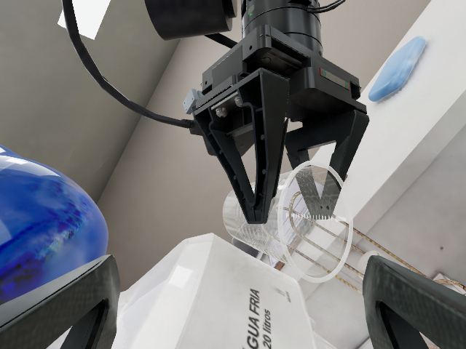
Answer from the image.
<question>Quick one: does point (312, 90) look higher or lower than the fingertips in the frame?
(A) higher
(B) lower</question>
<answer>A</answer>
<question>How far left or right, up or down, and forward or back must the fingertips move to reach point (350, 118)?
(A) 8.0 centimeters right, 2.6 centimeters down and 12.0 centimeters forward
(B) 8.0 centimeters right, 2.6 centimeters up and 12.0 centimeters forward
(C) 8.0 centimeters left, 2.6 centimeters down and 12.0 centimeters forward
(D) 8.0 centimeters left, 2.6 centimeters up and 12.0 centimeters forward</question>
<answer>B</answer>
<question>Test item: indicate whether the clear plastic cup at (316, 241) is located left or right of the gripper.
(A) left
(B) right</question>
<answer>B</answer>
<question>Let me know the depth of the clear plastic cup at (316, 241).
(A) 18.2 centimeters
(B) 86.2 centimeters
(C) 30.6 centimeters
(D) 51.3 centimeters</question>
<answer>A</answer>
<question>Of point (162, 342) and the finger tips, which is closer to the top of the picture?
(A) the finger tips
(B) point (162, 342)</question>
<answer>A</answer>
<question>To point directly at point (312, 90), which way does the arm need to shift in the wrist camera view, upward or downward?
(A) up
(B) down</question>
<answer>A</answer>
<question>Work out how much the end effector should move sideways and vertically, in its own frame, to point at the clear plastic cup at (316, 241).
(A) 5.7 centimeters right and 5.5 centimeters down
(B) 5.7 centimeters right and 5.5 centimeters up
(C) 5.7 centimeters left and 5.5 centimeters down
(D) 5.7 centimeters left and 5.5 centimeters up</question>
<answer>A</answer>
